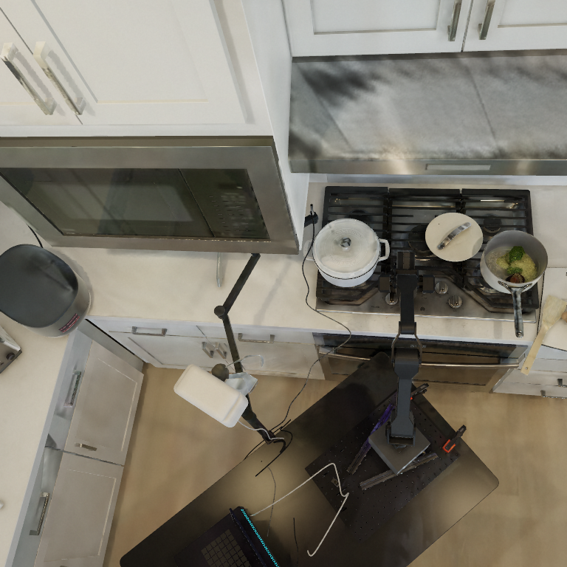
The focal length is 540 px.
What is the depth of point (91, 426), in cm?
235.9
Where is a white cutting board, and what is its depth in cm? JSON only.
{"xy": [554, 285], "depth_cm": 188.4}
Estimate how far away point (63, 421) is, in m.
2.123
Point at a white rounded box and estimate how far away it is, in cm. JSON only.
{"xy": [212, 391], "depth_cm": 130.2}
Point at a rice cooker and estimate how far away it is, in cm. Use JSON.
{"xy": [57, 303], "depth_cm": 195.7}
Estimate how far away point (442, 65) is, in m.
1.188
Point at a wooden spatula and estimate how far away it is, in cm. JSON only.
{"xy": [550, 317], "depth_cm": 183.4}
